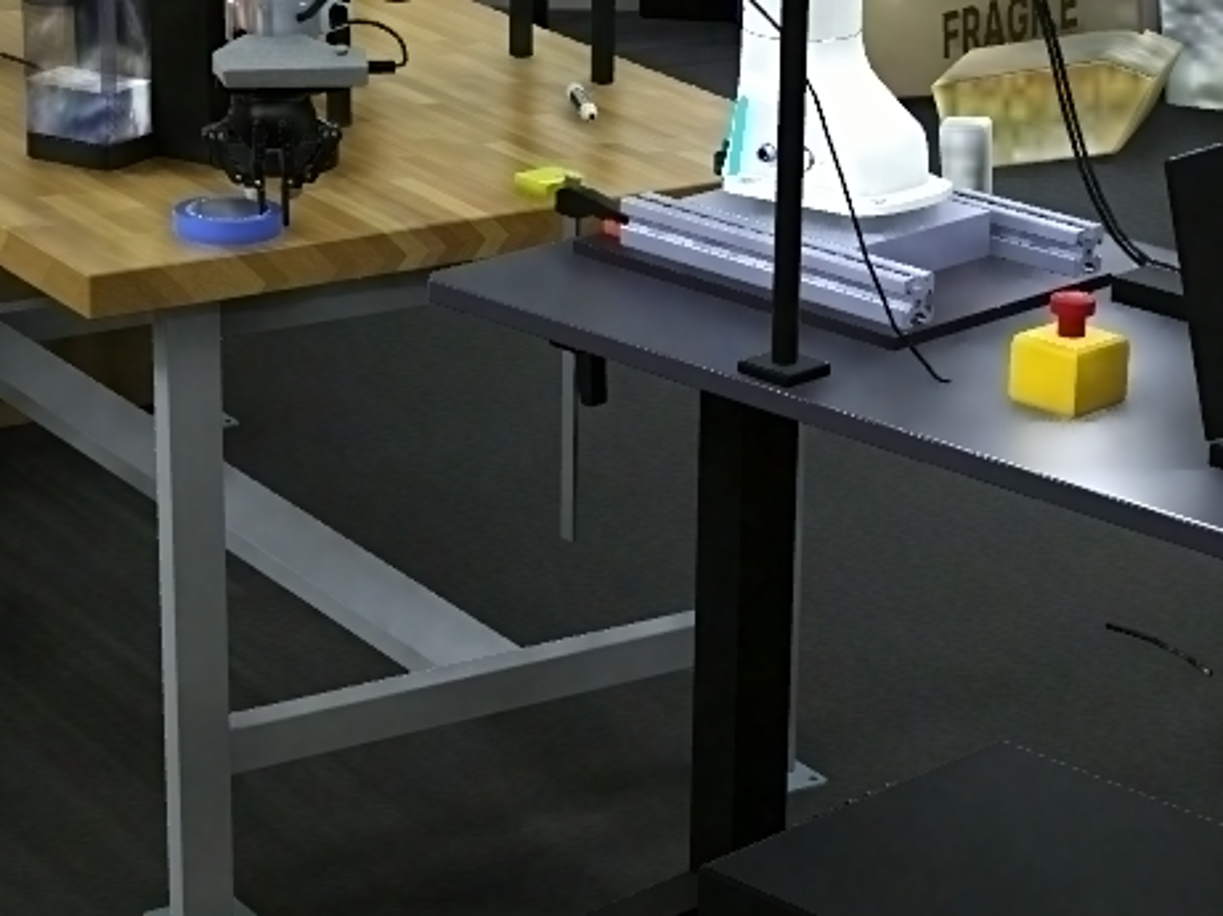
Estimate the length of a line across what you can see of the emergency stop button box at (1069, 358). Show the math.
True size: about 10.3 cm
Opposite edges: (1066, 416), (1074, 292)
Size in the image = sqrt((1074 - 1066)^2 + (416 - 292)^2) = 124 px
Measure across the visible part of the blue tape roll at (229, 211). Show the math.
True size: about 9.9 cm
Opposite edges: (175, 219), (280, 219)
Size in the image = 280 - 175 = 105 px
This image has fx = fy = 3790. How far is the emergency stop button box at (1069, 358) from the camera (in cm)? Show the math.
Distance = focal length * true size / size in the image = 3790 * 10.3 / 124 = 314.8 cm
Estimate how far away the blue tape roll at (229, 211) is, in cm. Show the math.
Distance = focal length * true size / size in the image = 3790 * 9.9 / 105 = 357.3 cm
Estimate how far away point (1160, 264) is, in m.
3.494
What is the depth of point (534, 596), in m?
4.703
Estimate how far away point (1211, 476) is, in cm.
303.0
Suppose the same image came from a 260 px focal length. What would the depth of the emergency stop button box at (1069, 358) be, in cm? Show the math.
Distance = focal length * true size / size in the image = 260 * 10.3 / 124 = 21.6 cm
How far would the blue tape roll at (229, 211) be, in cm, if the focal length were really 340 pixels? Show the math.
Distance = focal length * true size / size in the image = 340 * 9.9 / 105 = 32.1 cm
